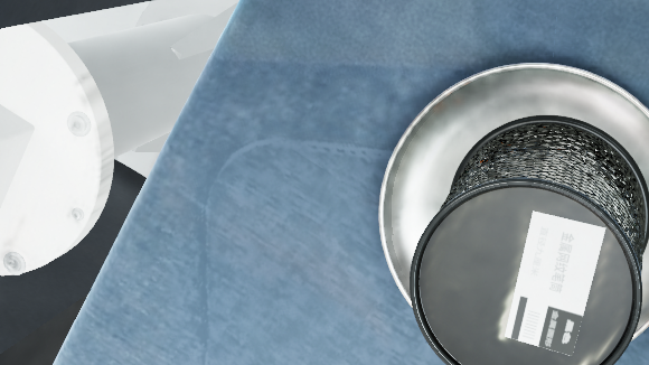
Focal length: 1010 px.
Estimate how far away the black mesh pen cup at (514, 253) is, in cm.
34.9
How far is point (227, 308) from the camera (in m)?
0.493
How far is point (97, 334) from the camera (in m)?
0.513
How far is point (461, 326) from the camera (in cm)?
36.3
